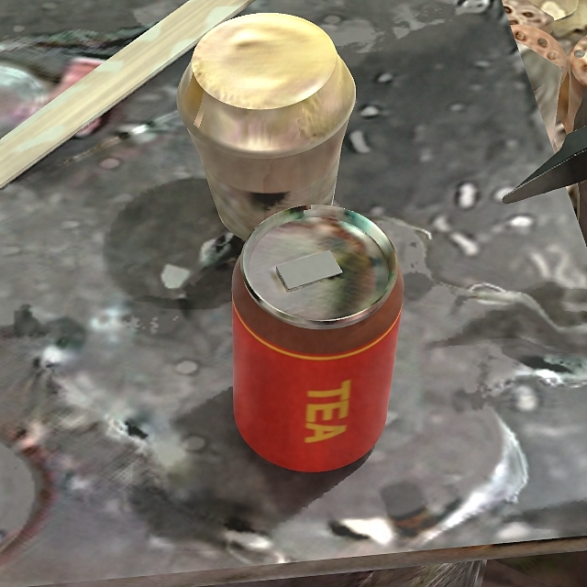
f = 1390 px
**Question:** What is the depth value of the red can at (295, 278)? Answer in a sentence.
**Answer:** The camera is separated from the red can at (295, 278) by 51.6 cm.

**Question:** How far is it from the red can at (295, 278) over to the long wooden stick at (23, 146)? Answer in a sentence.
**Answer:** distance from the red can at (295, 278) to the long wooden stick at (23, 146) is roughly 23.0 cm

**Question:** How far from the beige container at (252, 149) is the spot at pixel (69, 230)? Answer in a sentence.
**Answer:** The actual distance between the spot at pixel (69, 230) and the beige container at (252, 149) is close to 12.1 cm.

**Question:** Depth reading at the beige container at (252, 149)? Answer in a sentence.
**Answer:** The beige container at (252, 149) lies at roughly 58.6 cm from the camera.

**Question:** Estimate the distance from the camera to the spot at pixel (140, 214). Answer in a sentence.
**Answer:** The depth of the spot at pixel (140, 214) is 66.9 cm.

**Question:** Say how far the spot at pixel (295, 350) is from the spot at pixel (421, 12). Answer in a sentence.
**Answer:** Measured in 3D, the distance from the spot at pixel (295, 350) to the spot at pixel (421, 12) is 32.3 cm.

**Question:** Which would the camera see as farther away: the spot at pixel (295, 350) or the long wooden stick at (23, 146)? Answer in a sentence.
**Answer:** For the spot at pixel (295, 350) versus the long wooden stick at (23, 146), the deeper object is the long wooden stick at (23, 146).

